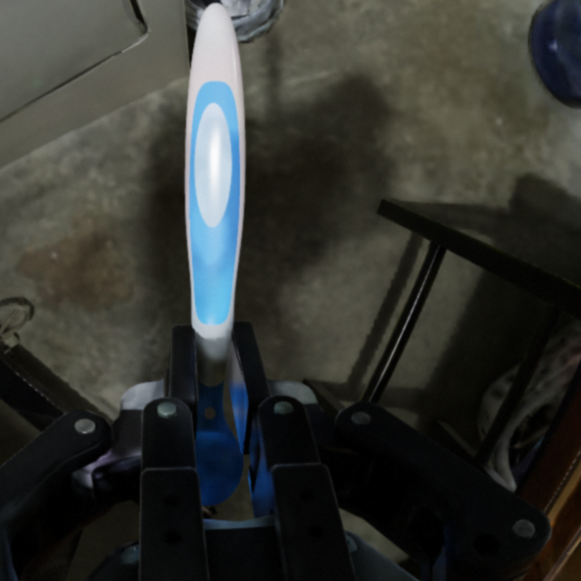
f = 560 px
Checking: how far is the blue white utensil @ x=213, y=79 from the spot at x=55, y=323? Roughly is fine. 1.06 m.
Let me know the depth of the spot at x=241, y=253. Roughly is fine. 1.13 m.
I'm trying to tell which is farther from the camera, the spot at x=42, y=401 or the blue white utensil @ x=213, y=79. The spot at x=42, y=401.
How far away does the spot at x=256, y=324 sit from the point where this was shot? Roughly is fine. 1.16 m.
How far is the spot at x=212, y=398 away from the spot at x=297, y=254? Roughly is fine. 0.98 m.
